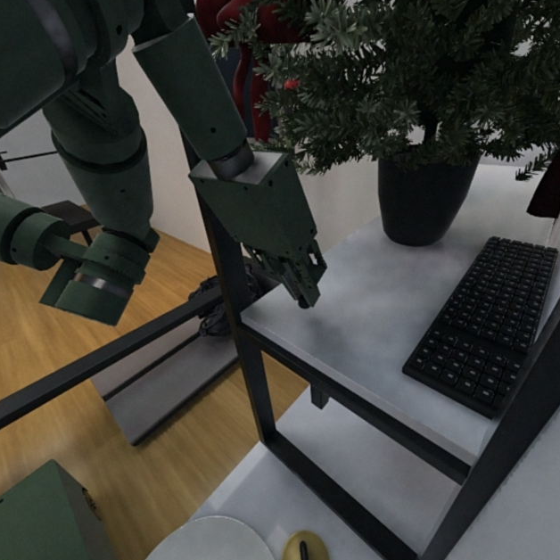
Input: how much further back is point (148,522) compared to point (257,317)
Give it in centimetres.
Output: 63.4 centimetres
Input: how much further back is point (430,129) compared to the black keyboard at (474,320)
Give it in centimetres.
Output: 12.2 centimetres
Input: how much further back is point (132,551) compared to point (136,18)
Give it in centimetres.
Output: 87.2 centimetres
